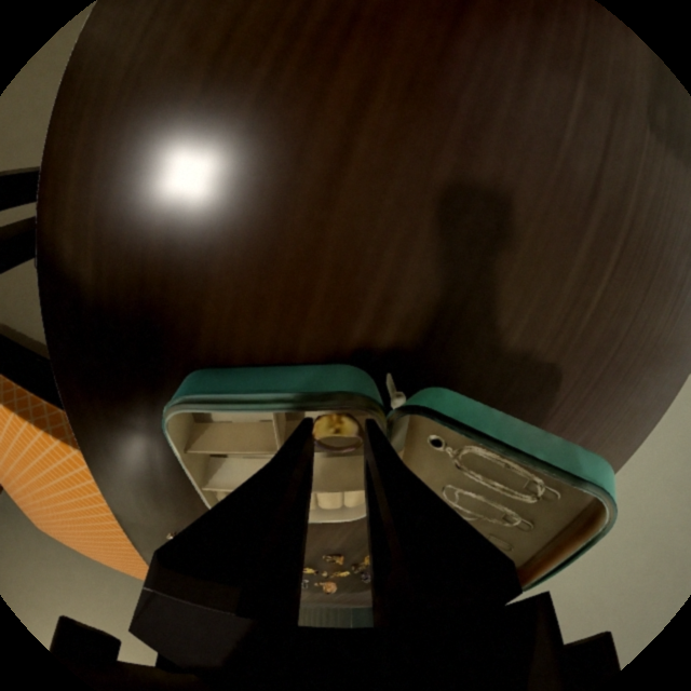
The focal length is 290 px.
Pick the farther one: the gold ring located at 344,421 or the spot at 245,461. Reply in plain English.
Of the gold ring located at 344,421 and the spot at 245,461, the one farther from the camera is the spot at 245,461.
i need the depth for the spot at 284,553
Reply in plain English.
From where the picture was taken, the spot at 284,553 is about 77 millimetres away.
How far away does the spot at 220,435 sit from the point where this was shot? Reply in plain English.
The range from the camera to the spot at 220,435 is 127 millimetres.
From where this photo was taken, how far away is the spot at 209,500? Reply in plain English.
Measured from the camera, the spot at 209,500 is 137 millimetres away.
I want to know how far the spot at 384,472 is from the camera. Reply in plain English.
The camera is separated from the spot at 384,472 by 69 millimetres.
depth of the spot at 557,545 relative to the spot at 285,658, how much more
Reply in plain English.
Relative to the spot at 285,658, the spot at 557,545 is further back by 61 millimetres.
